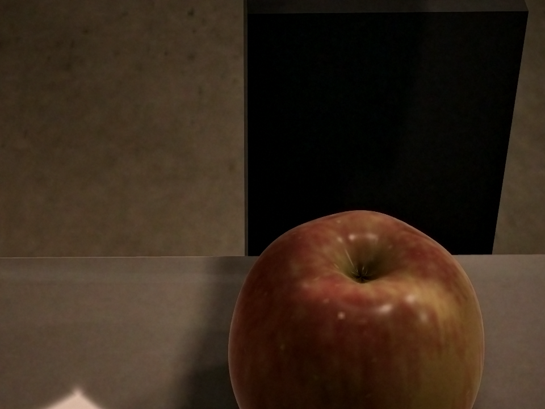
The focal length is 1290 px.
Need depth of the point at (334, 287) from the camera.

Approximately 36.7 centimeters

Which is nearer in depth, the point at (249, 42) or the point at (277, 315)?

The point at (277, 315)

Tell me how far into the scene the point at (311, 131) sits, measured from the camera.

Approximately 68.3 centimeters

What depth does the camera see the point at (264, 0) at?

Approximately 64.8 centimeters

